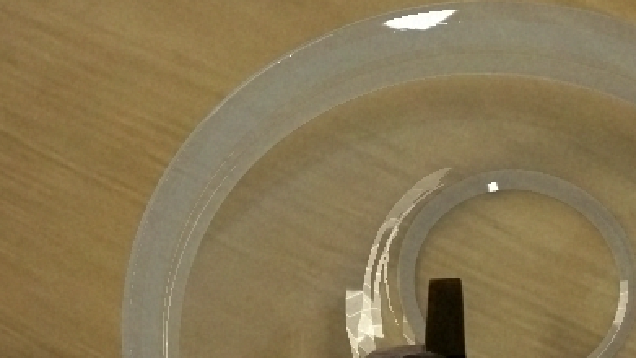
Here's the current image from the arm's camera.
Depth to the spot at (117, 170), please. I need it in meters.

About 0.269 meters

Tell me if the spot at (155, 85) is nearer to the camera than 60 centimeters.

Yes

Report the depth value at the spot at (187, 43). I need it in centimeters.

About 24.8 centimeters

